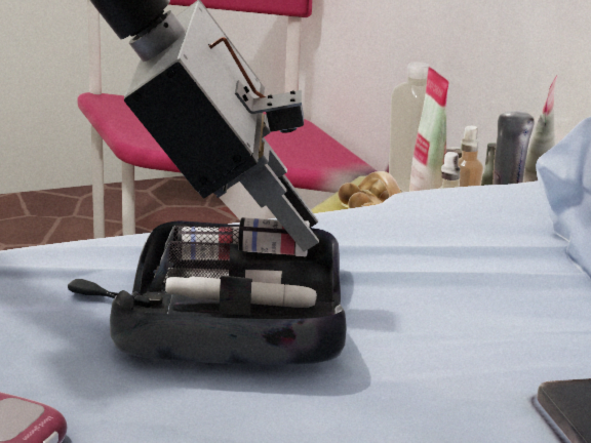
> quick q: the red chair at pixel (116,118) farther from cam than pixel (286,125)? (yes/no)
Yes
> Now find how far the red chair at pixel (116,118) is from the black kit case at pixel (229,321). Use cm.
163.8
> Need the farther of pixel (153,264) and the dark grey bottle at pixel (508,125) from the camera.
dark grey bottle at pixel (508,125)
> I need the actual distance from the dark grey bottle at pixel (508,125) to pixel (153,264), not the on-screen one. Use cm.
61.6
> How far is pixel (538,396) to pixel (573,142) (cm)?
27.8
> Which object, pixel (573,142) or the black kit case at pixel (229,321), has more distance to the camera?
pixel (573,142)
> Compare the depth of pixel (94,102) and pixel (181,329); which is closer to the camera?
pixel (181,329)
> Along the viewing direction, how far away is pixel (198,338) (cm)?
69.8
